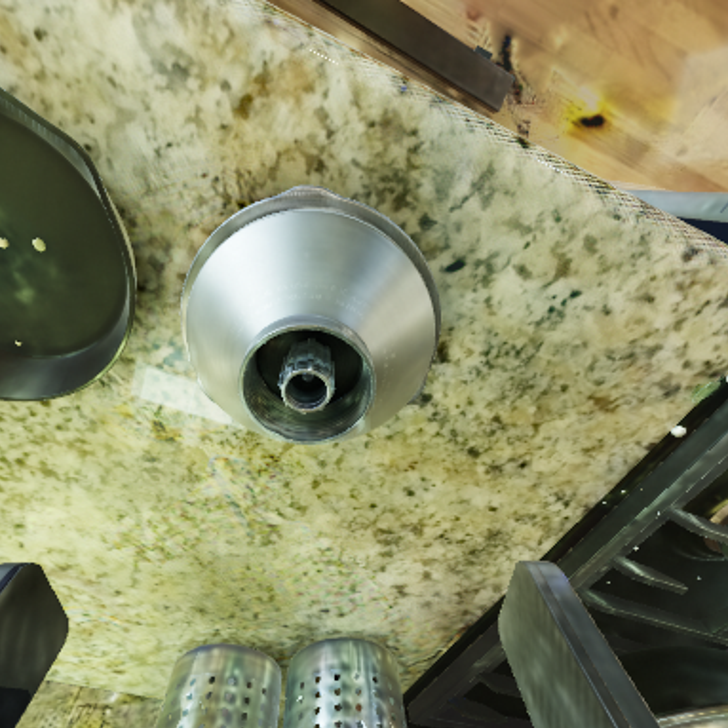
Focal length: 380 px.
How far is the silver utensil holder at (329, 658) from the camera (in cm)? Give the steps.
Actual size ~ 11.3 cm
Opposite edges: (285, 698), (402, 698)
Size in pixels = 402 - 285 = 117 px
Distance from the camera = focal length * actual size / size in pixels = 380 * 11.3 / 117 = 36.7 cm
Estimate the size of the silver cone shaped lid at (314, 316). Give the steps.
Actual size ~ 12.7 cm
Opposite edges: (192, 365), (431, 270)
Size in pixels = sqrt((431 - 192)**2 + (365 - 270)**2) = 257 px
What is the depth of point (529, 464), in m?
0.281
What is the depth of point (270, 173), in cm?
19.0
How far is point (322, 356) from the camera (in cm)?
16.1
